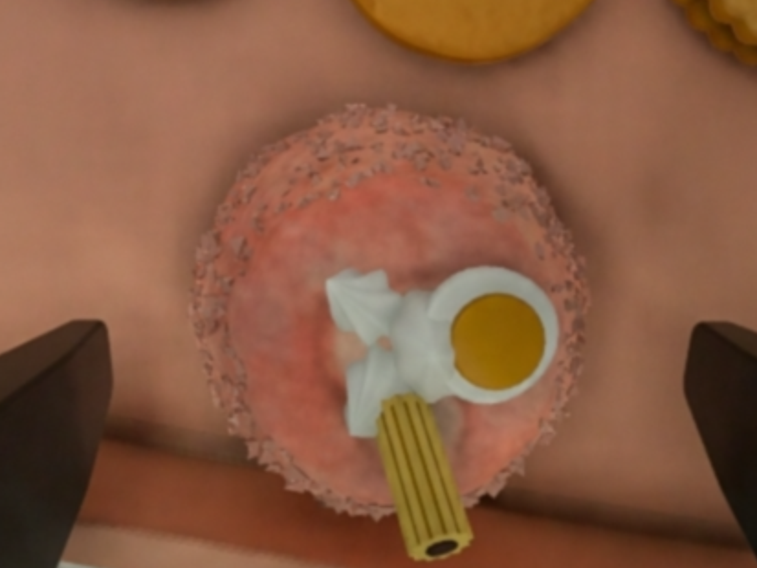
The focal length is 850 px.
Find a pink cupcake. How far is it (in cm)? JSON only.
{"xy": [389, 277], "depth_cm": 9.9}
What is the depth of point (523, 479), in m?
0.134
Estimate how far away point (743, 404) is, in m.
0.093
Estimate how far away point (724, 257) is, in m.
0.130
